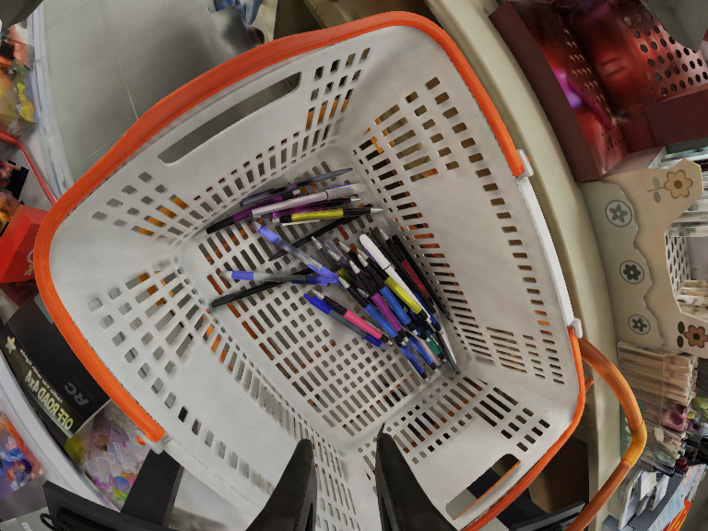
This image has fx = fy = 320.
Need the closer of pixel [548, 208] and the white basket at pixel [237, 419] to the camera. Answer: The white basket at pixel [237, 419].
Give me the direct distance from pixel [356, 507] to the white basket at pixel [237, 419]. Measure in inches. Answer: Approximately 8.6 inches.
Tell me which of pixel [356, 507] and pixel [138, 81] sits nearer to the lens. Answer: Pixel [356, 507].
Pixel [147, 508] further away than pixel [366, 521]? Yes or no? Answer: No.
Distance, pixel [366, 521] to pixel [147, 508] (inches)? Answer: Approximately 10.7 inches.
